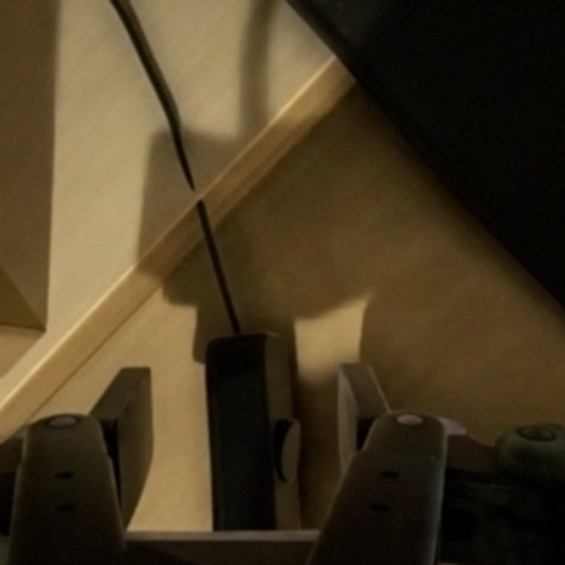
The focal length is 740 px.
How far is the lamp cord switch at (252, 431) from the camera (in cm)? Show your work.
True size ≈ 2.2 cm
Endpoints: (208, 434), (299, 429)
Apparent size = √((299 − 208)² + (434 − 429)²) = 91 px
Depth = focal length × true size / apparent size = 740 × 2.2 / 91 = 17.9 cm
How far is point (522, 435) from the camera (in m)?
0.112
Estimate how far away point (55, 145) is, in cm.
20.3
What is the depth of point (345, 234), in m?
0.189
